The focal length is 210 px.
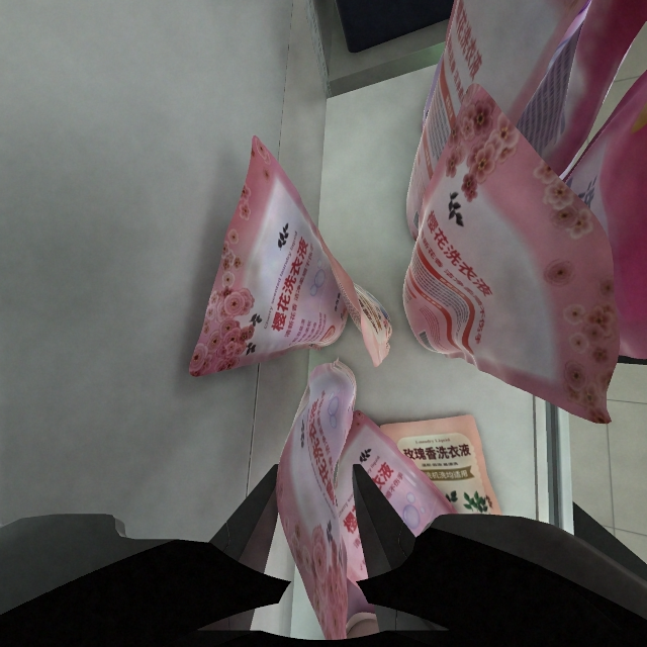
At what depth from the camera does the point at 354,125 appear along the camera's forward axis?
334mm

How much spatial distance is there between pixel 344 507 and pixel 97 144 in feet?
1.089

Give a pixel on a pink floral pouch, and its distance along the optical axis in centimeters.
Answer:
(322, 540), 11.6 centimeters

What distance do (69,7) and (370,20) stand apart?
441mm

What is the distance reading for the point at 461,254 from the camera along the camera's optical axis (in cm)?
12.0

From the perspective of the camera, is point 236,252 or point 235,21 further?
point 235,21

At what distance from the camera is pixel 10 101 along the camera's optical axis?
0.062m

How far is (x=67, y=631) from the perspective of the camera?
1.0 centimetres

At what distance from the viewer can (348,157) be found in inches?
13.06

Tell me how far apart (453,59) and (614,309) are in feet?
0.693

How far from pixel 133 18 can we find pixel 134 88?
29 millimetres

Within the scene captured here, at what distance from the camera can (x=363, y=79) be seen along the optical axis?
13.88 inches

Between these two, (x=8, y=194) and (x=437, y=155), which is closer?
(x=8, y=194)

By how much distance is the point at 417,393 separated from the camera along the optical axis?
0.267 metres

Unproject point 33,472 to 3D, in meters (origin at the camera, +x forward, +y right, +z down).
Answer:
(0.068, -0.094, 0.049)

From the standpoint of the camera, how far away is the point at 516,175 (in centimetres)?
8.0

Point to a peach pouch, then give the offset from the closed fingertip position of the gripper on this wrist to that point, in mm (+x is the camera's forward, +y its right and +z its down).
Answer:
[446,442], offset (132, 143, 59)

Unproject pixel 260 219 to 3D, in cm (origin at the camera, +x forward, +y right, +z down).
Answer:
(12.3, -3.7, -6.1)

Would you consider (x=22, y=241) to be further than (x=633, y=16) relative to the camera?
No
